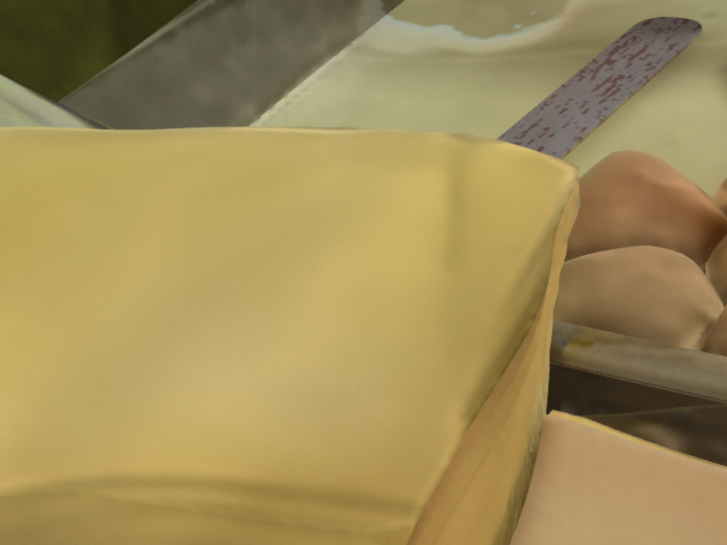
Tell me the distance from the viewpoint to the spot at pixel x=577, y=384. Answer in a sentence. The spot at pixel x=577, y=384 lies at roughly 0.225 meters from the camera.
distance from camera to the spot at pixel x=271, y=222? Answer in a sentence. Measured from the camera, the spot at pixel x=271, y=222 is 0.157 meters away.
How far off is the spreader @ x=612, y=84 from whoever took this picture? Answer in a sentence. The spreader @ x=612, y=84 lies at roughly 0.349 meters from the camera.
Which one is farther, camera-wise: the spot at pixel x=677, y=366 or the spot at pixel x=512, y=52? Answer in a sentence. When the spot at pixel x=677, y=366 and the spot at pixel x=512, y=52 are compared by camera distance, the farther is the spot at pixel x=512, y=52.
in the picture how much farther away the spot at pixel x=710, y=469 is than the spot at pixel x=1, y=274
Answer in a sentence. The spot at pixel x=710, y=469 sits deeper in the scene than the spot at pixel x=1, y=274, by 0.025 meters.
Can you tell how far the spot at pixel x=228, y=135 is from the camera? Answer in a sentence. Relative to the camera, the spot at pixel x=228, y=135 sits at a depth of 0.187 meters.
